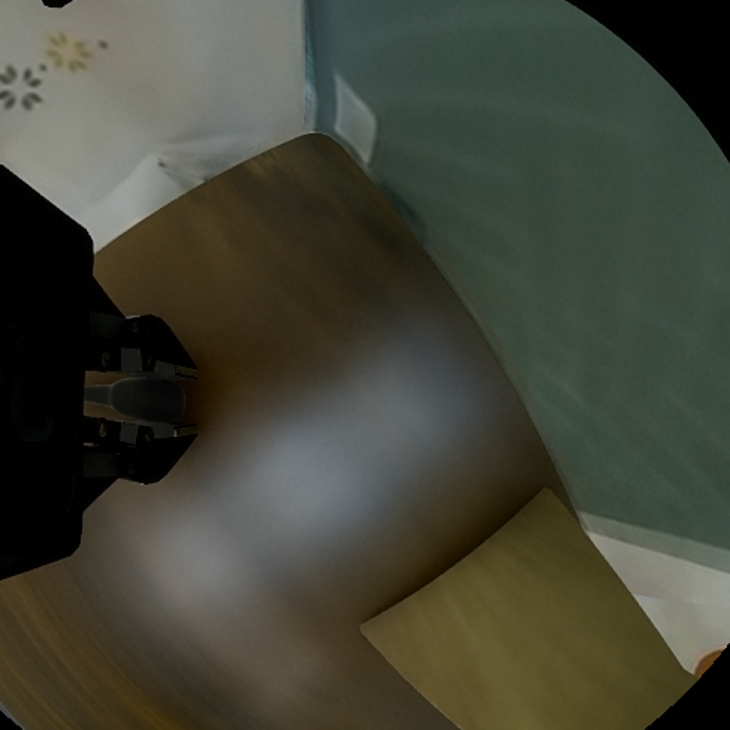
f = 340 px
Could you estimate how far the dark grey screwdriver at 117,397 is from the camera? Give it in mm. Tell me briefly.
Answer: 133 millimeters, roughly.
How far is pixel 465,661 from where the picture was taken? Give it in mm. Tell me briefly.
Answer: The camera is 93 millimeters from pixel 465,661.
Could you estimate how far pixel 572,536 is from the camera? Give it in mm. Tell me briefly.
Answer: Looks like 121 millimeters.
